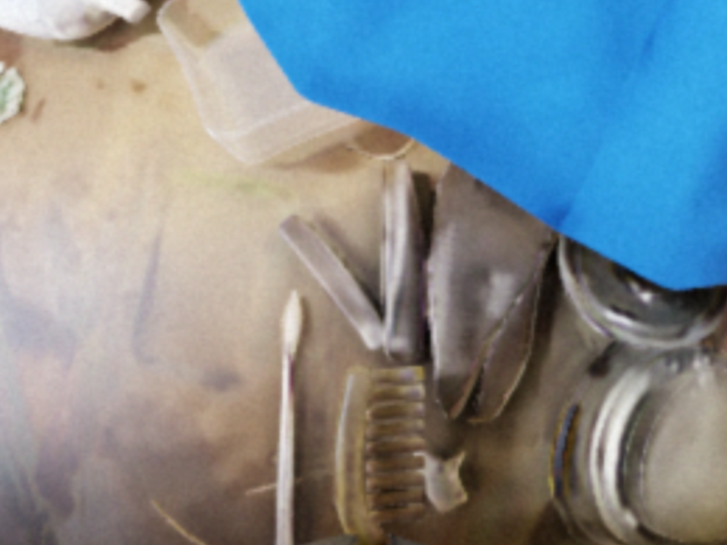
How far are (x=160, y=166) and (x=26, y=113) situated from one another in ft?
0.222

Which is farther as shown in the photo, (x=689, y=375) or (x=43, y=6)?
(x=43, y=6)

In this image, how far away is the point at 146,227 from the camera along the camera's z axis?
155 millimetres

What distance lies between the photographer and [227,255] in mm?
153

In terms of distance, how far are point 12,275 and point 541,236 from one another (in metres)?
0.169

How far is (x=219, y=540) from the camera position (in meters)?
0.139

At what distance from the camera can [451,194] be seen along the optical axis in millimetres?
140

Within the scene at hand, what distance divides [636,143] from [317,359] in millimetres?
101

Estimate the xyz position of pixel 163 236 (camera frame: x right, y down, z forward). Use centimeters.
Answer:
(-6.1, -1.2, 15.5)

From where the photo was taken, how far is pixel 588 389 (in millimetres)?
137

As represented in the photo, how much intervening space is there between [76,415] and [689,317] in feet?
0.607

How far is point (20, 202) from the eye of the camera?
0.159m

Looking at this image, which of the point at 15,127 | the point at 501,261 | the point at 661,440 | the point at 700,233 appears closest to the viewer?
the point at 700,233

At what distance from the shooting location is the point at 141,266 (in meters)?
0.153

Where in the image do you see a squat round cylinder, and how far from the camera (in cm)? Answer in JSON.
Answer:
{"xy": [616, 434], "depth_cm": 11.7}

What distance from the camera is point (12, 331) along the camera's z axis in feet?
0.498

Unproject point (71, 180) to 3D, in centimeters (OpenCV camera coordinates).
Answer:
(-9.8, -3.4, 16.0)

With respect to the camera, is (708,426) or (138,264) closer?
(708,426)
